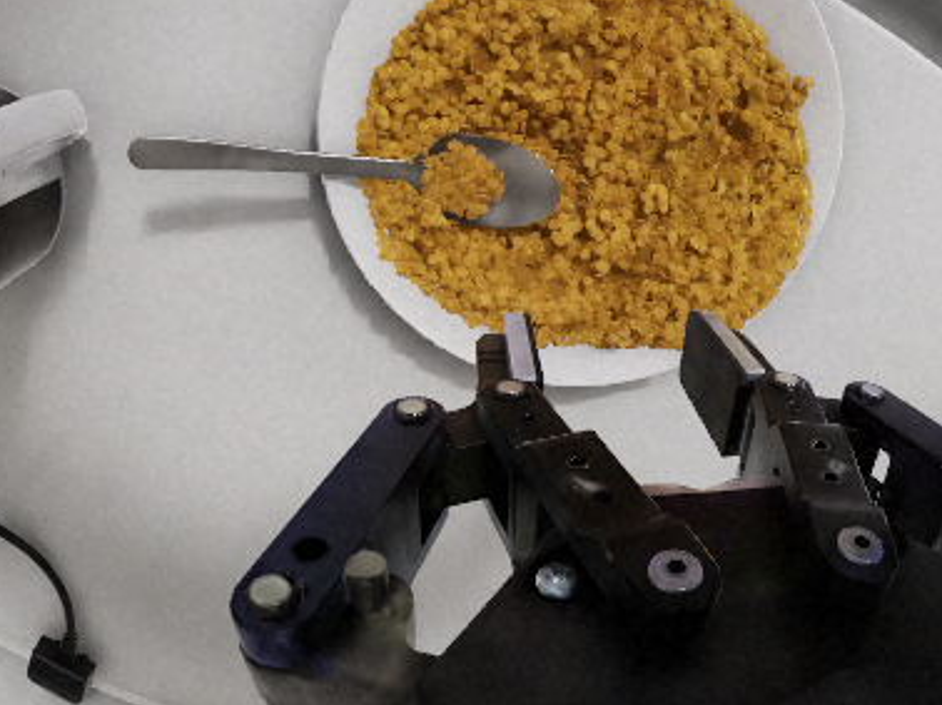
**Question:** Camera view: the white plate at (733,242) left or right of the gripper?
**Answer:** right

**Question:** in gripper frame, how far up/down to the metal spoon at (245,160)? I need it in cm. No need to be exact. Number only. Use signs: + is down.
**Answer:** -4

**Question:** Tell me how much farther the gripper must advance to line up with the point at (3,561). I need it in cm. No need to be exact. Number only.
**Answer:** 9

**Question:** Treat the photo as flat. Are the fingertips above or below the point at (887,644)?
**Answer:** above

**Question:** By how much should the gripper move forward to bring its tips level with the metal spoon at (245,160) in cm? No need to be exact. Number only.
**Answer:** 5

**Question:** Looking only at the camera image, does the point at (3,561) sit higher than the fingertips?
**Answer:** no

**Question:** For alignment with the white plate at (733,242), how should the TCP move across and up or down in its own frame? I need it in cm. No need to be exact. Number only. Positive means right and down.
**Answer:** [6, -1]

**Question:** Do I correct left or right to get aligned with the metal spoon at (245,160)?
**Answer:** left

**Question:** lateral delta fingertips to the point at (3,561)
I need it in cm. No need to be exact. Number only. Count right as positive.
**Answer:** -35

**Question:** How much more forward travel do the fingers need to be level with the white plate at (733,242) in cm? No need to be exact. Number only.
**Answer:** 6

